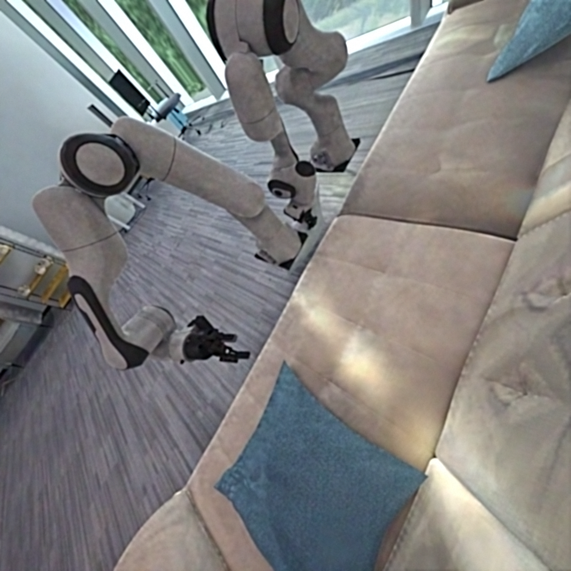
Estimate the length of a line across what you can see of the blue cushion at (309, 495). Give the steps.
Physical size ~ 35.9 cm
Edges: (270, 565), (349, 428)
Size in pixels = sqrt((349 - 270)**2 + (565 - 428)**2) = 158 px
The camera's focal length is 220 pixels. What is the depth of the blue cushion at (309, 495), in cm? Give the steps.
Depth = focal length * physical size / size in pixels = 220 * 35.9 / 158 = 50.0 cm
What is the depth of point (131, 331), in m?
0.554
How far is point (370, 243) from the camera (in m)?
0.816
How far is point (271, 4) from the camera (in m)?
0.432
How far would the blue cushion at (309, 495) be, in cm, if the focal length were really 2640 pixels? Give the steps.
Depth = focal length * physical size / size in pixels = 2640 * 35.9 / 158 = 599.8 cm
